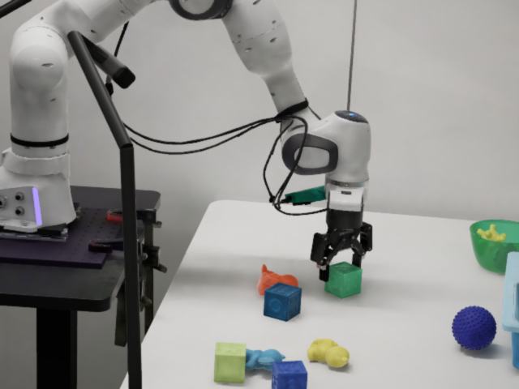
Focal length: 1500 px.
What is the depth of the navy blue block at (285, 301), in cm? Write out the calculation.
True size ≈ 7.4 cm
Edges: (264, 300), (300, 303)
Size in pixels = √((300 - 264)² + (303 - 300)²) = 36 px
Depth = focal length · true size / size in pixels = 1500 · 7.4 / 36 = 308.3 cm
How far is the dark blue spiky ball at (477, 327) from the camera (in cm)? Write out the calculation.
True size ≈ 8.2 cm
Edges: (451, 327), (496, 327)
Size in pixels = 496 - 451 = 45 px
Depth = focal length · true size / size in pixels = 1500 · 8.2 / 45 = 273.3 cm
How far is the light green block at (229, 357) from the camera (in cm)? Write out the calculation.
True size ≈ 7.3 cm
Edges: (228, 382), (230, 343)
Size in pixels = √((230 - 228)² + (382 - 343)²) = 39 px
Depth = focal length · true size / size in pixels = 1500 · 7.3 / 39 = 280.8 cm
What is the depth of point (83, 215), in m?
3.093
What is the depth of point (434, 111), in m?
3.494
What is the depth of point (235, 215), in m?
3.524
